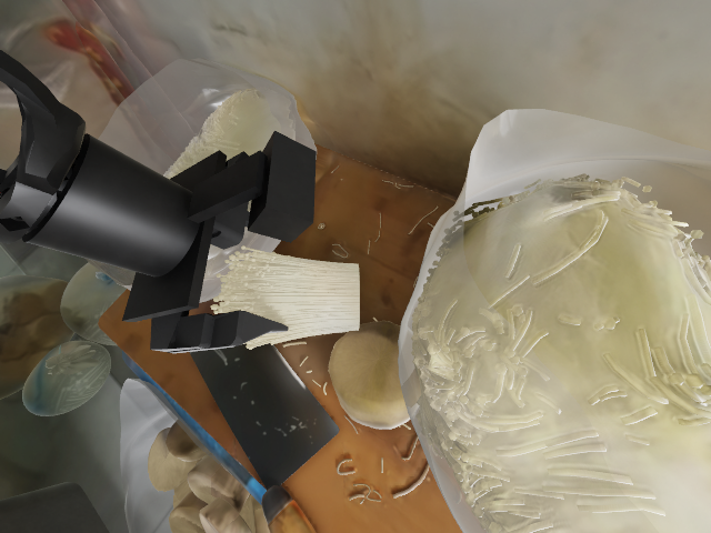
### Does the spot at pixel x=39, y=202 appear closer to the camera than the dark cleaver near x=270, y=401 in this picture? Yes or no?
yes

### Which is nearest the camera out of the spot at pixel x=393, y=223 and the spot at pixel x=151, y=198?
spot at pixel x=151, y=198

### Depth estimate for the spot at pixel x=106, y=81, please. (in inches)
16.8

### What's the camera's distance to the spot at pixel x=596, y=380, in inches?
4.9

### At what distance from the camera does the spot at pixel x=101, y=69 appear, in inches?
16.7

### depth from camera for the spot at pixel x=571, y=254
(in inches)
5.5

